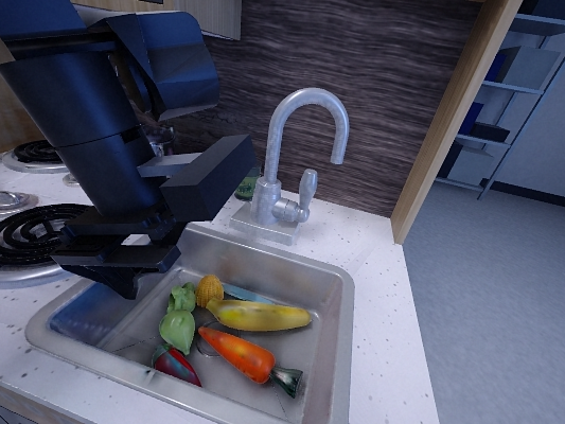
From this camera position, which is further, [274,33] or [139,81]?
[274,33]

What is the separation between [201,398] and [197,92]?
22.6 centimetres

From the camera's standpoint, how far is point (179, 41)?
0.183 metres

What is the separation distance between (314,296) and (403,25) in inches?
14.66

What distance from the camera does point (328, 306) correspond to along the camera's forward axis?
311mm

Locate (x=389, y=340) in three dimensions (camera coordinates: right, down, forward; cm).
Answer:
(10.5, 12.5, 23.2)

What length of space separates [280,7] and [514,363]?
1336mm

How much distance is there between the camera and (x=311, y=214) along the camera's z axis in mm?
415

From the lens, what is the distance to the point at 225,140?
20.6 cm

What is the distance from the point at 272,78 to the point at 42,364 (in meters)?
0.412

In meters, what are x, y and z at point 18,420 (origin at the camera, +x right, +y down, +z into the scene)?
(-0.248, 0.198, 0.247)

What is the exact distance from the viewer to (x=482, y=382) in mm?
806

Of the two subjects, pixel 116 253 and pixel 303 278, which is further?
pixel 303 278

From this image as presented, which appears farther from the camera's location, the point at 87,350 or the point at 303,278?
the point at 303,278

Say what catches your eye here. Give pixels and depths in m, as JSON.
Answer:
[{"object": "green vegetable", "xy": [180, 328], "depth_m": 0.261}, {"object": "orange carrot", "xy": [250, 355], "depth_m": 0.245}, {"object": "yellow banana", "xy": [278, 318], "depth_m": 0.285}, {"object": "green broccoli", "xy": [186, 292], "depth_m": 0.305}, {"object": "tap spout", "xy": [340, 145], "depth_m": 0.314}, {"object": "tap lever", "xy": [307, 176], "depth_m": 0.301}]

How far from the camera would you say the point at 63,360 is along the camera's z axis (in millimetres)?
189

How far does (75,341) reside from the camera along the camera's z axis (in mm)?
198

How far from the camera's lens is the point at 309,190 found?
307 mm
